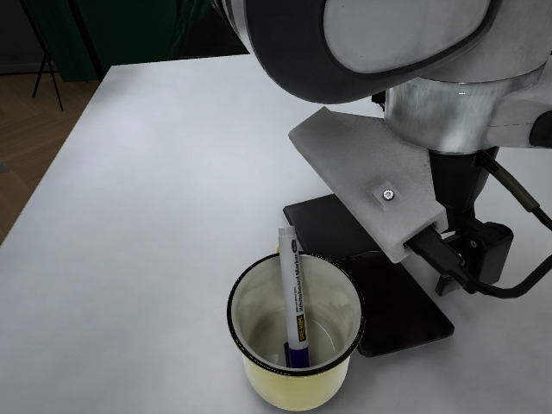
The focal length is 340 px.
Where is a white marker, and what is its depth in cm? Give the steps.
Pixel: (290, 246)
Opposite edges: (286, 226), (298, 349)
Apparent size = sqrt((298 - 286)**2 + (349 - 226)**2) = 124 px
Physical size ~ 9.3 cm
Depth = focal length * physical size / apparent size = 340 * 9.3 / 124 = 25.5 cm
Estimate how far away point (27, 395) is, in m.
0.282
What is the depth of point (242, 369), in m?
0.291
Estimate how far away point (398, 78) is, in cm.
14.4
